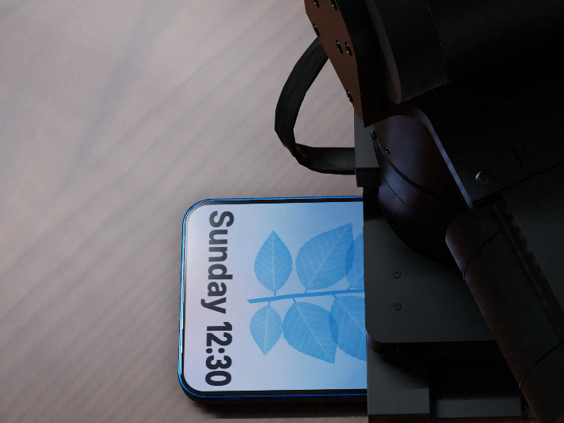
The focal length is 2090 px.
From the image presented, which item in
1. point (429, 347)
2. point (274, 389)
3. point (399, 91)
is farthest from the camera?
point (274, 389)

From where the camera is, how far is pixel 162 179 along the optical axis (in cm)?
77.2

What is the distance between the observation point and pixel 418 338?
0.62 meters

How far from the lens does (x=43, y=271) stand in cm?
76.2

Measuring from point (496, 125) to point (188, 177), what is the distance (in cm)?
28.0

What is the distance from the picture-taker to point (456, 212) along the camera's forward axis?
58.0 cm

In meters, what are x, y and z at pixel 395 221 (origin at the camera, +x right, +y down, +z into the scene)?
(0.034, 0.003, 0.617)

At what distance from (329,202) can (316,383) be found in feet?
0.23

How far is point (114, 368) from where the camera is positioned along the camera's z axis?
0.75 meters

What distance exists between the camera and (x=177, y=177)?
2.532ft

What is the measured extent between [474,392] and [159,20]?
0.763 feet

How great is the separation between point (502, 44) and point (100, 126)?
32.8 cm

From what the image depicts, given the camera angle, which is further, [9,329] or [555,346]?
[9,329]

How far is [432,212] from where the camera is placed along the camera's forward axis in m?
0.59

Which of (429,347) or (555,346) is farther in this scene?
(429,347)

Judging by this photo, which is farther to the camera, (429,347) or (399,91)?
(429,347)

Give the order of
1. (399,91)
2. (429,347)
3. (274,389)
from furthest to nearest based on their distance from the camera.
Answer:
(274,389) > (429,347) > (399,91)

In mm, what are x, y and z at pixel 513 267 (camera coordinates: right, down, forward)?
(57, 14, 515)

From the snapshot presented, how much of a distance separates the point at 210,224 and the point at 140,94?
0.207ft

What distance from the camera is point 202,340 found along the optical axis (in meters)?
0.74

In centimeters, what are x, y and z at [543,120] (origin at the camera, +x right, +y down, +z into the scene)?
(6.3, -2.2, 50.4)

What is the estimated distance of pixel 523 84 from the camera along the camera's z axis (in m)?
0.51

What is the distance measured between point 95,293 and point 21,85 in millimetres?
89
